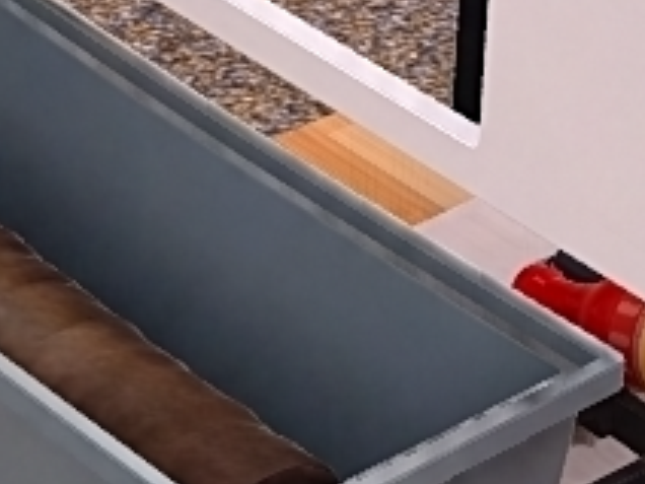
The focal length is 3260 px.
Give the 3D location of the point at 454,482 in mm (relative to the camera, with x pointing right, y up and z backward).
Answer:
(26, -47, -632)

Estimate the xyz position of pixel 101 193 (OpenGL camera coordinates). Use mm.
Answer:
(-51, 11, -752)

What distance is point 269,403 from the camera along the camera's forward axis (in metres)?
0.722

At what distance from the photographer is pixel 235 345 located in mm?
726

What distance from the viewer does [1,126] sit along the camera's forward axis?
2.553 ft

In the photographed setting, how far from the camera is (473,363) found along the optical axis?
66.8 cm

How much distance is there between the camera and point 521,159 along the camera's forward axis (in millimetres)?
559

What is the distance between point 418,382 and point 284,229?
48 millimetres

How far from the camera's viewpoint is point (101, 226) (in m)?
0.755

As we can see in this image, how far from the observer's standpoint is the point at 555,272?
90.4cm

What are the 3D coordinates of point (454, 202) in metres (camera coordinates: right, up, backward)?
(0.040, 0.012, -0.993)

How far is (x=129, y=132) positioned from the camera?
0.738 metres

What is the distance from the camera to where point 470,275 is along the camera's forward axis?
2.185 ft

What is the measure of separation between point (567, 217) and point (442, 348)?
123 millimetres
